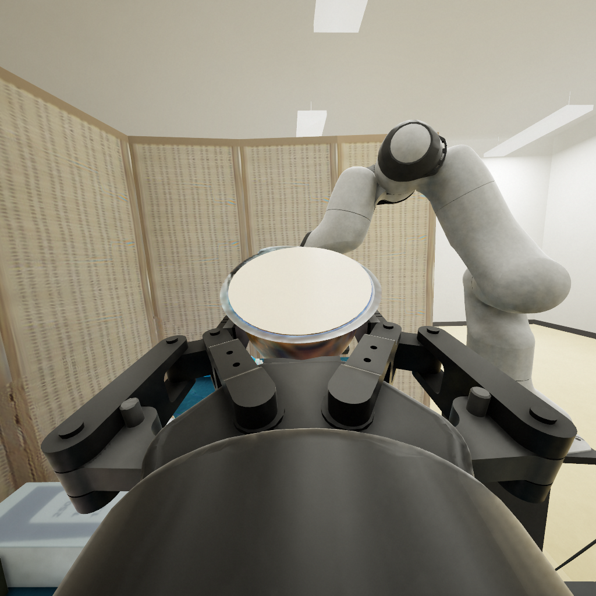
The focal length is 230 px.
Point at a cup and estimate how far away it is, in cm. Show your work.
Position in the image: (287, 281)
Edges: (220, 299), (378, 307)
Apparent size = √((378 − 220)² + (307 − 299)²) = 158 px
Actual size ≈ 8.3 cm
Distance = focal length × actual size / apparent size = 230 × 8.3 / 158 = 12.1 cm
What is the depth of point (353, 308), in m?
0.112
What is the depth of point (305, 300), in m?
0.118
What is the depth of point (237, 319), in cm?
11.1
